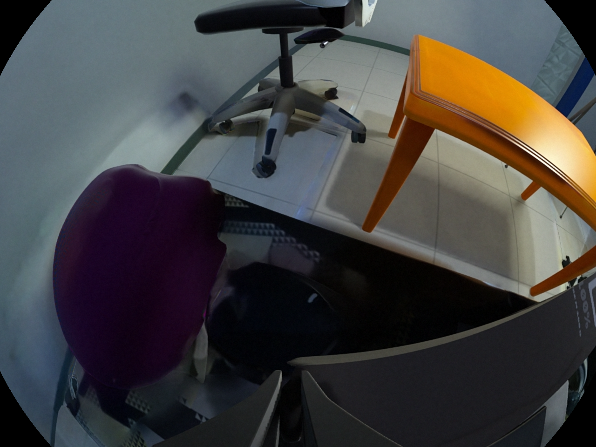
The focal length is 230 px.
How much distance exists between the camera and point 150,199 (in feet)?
1.14

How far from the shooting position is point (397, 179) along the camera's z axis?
43.1 cm

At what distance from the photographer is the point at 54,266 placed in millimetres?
285

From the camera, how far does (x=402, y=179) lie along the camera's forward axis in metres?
0.43

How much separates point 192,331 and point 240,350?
103 mm

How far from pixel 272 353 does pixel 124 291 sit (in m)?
0.29

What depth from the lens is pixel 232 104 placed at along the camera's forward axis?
0.81 m

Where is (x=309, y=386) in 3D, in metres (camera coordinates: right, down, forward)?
(0.004, 0.060, 0.070)

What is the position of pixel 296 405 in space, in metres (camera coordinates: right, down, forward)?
(-0.001, 0.076, 0.074)

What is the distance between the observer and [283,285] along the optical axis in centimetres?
42.8

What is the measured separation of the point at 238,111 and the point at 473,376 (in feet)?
3.16

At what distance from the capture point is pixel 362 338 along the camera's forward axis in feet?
1.36

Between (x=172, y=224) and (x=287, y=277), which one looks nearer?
(x=172, y=224)

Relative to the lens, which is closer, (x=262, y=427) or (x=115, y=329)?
(x=262, y=427)

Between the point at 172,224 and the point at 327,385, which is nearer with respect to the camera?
the point at 327,385

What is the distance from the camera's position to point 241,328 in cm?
40.7

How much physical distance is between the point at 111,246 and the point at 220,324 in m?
0.26

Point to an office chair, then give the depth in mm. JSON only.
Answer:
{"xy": [342, 11], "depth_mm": 374}
